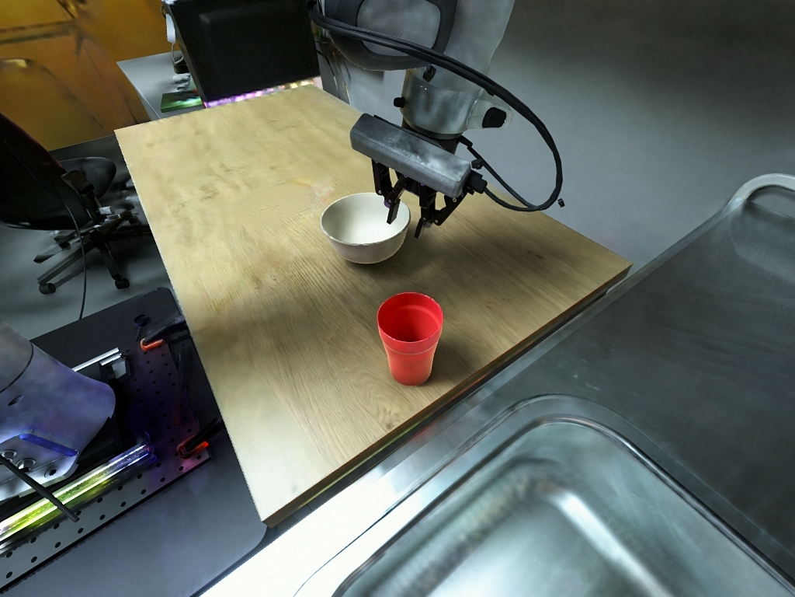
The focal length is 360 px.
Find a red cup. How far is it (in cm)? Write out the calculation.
Pixel: (413, 312)
Edges: (410, 292), (410, 386)
Size in the image = 386 − 292 = 94 px
True size ≈ 12.0 cm
Distance from the camera = focal length × true size ÷ size in the image = 360 × 12.0 ÷ 94 = 46.0 cm
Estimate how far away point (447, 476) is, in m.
0.39
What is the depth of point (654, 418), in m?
0.42
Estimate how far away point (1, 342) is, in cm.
40.7
